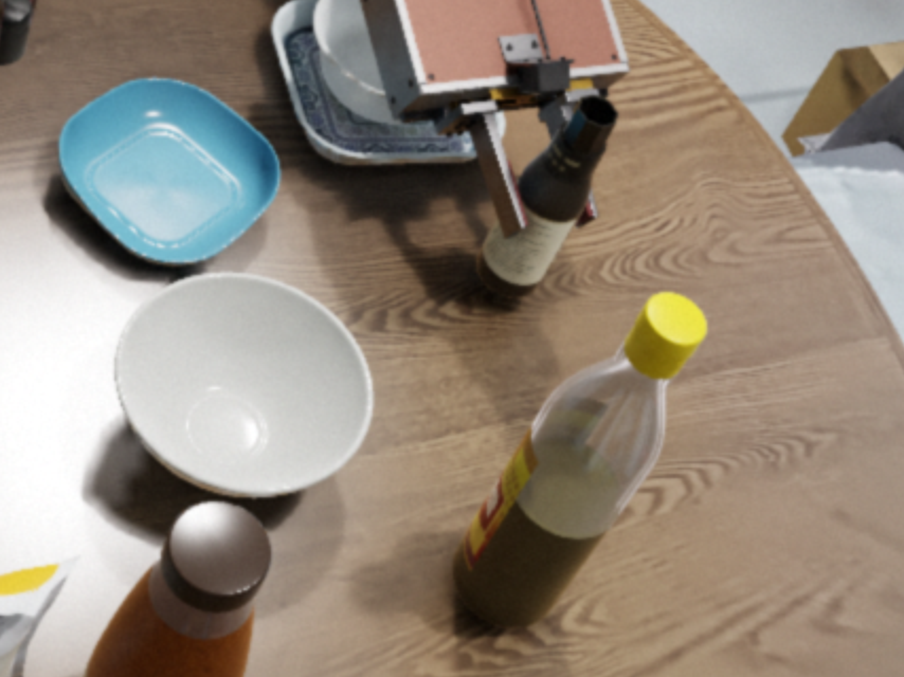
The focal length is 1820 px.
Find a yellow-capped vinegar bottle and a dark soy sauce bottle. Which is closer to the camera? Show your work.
Yellow-capped vinegar bottle: at (576, 493), depth ≈ 90.6 cm
Dark soy sauce bottle: at (521, 263), depth ≈ 111.9 cm
Compare the depths: 90.6 < 111.9
Closer: yellow-capped vinegar bottle
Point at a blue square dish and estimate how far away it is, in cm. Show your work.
Pixel: (204, 195)
Opposite edges: (97, 97), (237, 236)
Apparent size = sqrt((237 - 97)^2 + (236 - 97)^2) = 197 px
Actual size ≈ 12.9 cm
Distance from the camera = focal length * actual size / apparent size = 1820 * 12.9 / 197 = 119.2 cm
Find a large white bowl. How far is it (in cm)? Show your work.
Pixel: (278, 415)
Opposite edges: (116, 385), (372, 385)
Apparent size = 372 - 116 = 256 px
Actual size ≈ 14.3 cm
Distance from the camera = focal length * actual size / apparent size = 1820 * 14.3 / 256 = 101.7 cm
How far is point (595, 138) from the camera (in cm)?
104.7
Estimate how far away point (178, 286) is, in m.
1.02
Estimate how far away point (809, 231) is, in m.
1.29
